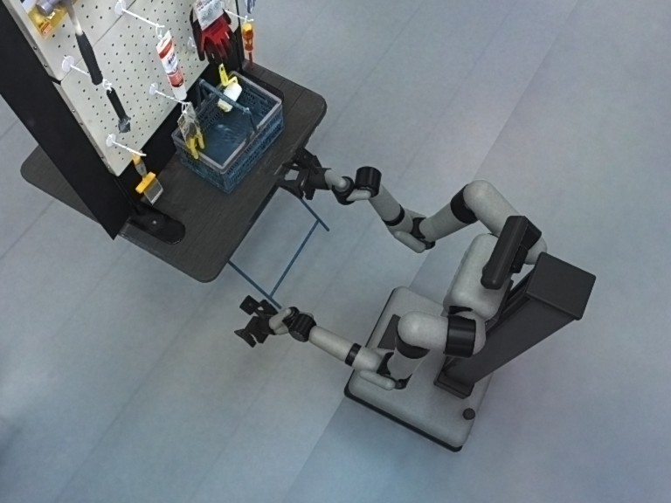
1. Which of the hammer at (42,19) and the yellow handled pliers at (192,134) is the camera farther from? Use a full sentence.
As for the hammer at (42,19) and the yellow handled pliers at (192,134), the farther away is the yellow handled pliers.
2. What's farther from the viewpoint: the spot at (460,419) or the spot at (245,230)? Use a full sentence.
Comparing the spot at (245,230) and the spot at (460,419), the more distant object is the spot at (460,419).
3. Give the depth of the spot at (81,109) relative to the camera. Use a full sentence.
Seen from the camera, the spot at (81,109) lies at a depth of 1.3 meters.
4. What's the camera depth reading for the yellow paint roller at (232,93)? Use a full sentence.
The distance between the lens and the yellow paint roller at (232,93) is 1.7 meters.
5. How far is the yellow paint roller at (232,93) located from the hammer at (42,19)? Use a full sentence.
Taking depth into account, the yellow paint roller at (232,93) and the hammer at (42,19) are 0.8 meters apart.
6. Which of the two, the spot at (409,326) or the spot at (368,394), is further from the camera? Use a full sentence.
Of the spot at (409,326) and the spot at (368,394), the camera is farther from the spot at (368,394).
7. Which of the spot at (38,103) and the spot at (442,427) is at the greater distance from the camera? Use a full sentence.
Of the spot at (38,103) and the spot at (442,427), the one farther from the camera is the spot at (442,427).
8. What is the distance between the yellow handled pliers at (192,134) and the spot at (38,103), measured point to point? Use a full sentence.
Going straight from the yellow handled pliers at (192,134) to the spot at (38,103) covers 0.5 meters.
